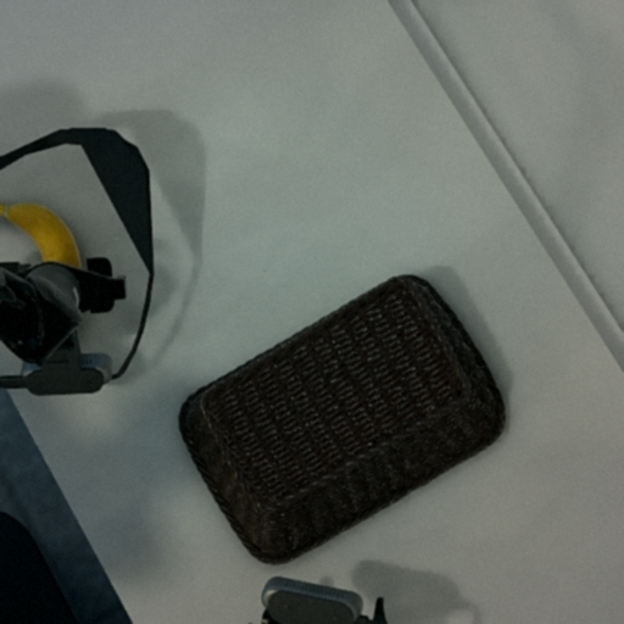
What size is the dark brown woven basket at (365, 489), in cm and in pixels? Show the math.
True size ≈ 30.0 cm
Opposite edges: (212, 495), (473, 343)
Apparent size = √((473 - 212)² + (495 - 343)²) = 302 px
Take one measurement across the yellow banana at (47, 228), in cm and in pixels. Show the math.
True size ≈ 3.4 cm
Opposite edges: (34, 241), (59, 218)
Apparent size = √((59 - 34)² + (241 - 218)²) = 34 px
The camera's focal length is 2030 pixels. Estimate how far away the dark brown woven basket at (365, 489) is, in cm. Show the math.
Depth = focal length × true size / apparent size = 2030 × 30.0 / 302 = 201.7 cm
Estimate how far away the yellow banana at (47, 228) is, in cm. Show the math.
Depth = focal length × true size / apparent size = 2030 × 3.4 / 34 = 203.0 cm
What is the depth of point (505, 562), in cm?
199.4
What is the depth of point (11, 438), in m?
2.82
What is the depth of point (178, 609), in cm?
199.4
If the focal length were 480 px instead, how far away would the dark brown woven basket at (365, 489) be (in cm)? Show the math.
Depth = focal length × true size / apparent size = 480 × 30.0 / 302 = 47.7 cm
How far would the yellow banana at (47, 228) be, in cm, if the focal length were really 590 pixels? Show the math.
Depth = focal length × true size / apparent size = 590 × 3.4 / 34 = 59.0 cm
